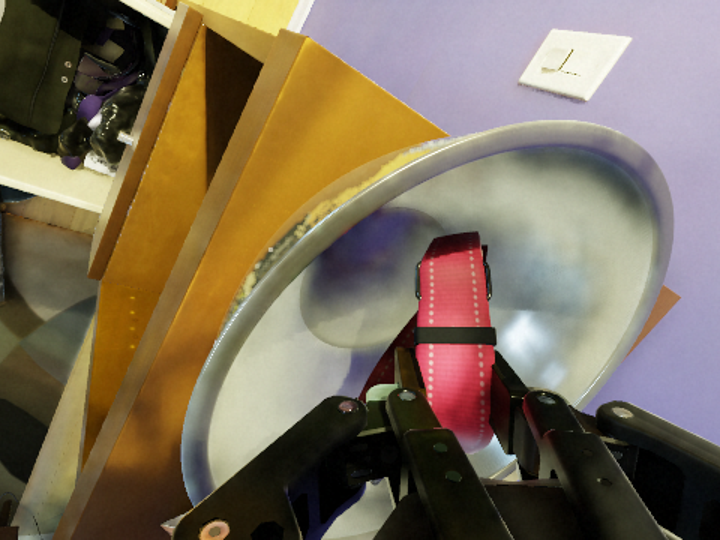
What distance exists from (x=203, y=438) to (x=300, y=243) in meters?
0.062

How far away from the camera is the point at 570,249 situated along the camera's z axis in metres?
0.197

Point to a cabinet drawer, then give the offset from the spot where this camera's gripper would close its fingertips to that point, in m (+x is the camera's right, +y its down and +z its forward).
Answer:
[167,74], offset (-0.246, -0.256, 0.291)

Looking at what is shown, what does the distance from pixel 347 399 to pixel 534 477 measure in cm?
5.9

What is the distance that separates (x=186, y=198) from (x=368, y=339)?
15.44 inches

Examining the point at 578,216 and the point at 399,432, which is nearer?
the point at 399,432

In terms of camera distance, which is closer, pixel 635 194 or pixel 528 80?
pixel 635 194

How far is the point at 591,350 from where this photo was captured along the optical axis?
208mm

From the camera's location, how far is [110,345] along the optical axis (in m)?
0.454

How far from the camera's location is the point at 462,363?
0.491 ft

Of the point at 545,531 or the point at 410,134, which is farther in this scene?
the point at 410,134

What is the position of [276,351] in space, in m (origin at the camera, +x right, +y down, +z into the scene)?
(-0.039, 0.038, 0.195)

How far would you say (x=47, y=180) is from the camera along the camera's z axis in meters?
0.619

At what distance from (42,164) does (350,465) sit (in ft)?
2.510

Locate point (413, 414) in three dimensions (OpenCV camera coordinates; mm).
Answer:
(14, 39, 112)

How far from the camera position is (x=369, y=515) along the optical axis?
0.201 m

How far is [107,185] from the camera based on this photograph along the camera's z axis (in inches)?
27.95

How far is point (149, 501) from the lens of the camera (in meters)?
0.229

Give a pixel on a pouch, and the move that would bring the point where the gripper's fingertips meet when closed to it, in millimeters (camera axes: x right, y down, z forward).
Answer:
(6,36), offset (-501, -349, 384)
